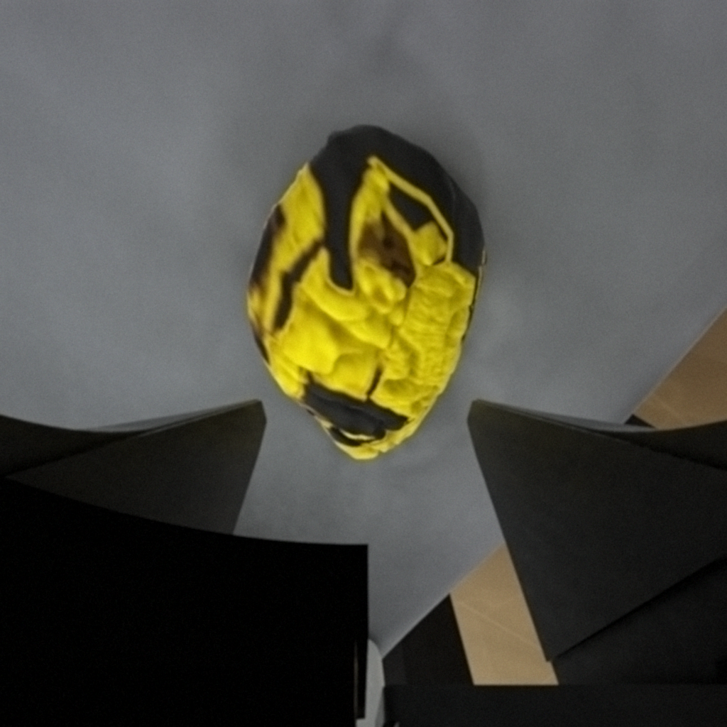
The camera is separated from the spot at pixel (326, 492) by 31.7cm.
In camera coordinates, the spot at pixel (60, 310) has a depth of 26.6cm.
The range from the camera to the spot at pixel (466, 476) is 31.4cm.
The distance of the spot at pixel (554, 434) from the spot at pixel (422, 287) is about 12.0cm.
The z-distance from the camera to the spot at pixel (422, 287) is 18.3cm.
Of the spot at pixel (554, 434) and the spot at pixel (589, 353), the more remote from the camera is the spot at pixel (589, 353).
